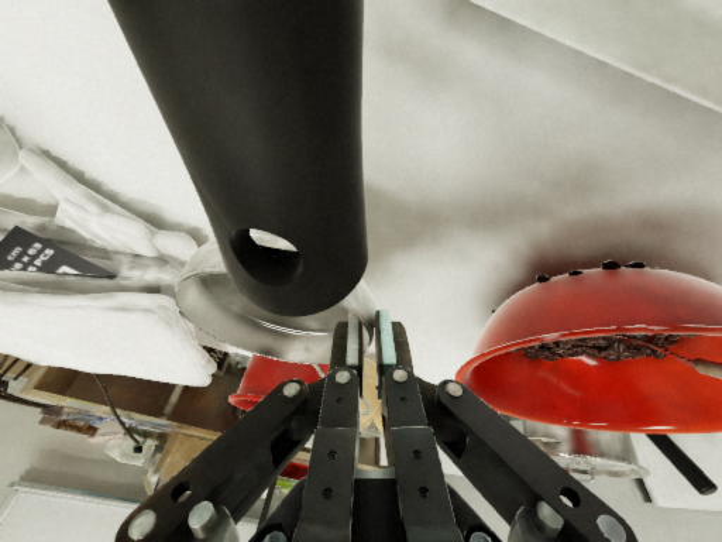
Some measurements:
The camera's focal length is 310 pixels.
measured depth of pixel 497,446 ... 91 mm.
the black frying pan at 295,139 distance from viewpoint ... 34 mm.
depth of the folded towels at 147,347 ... 236 mm.
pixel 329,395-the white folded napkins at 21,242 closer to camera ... Pixel 329,395.
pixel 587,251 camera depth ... 160 mm.
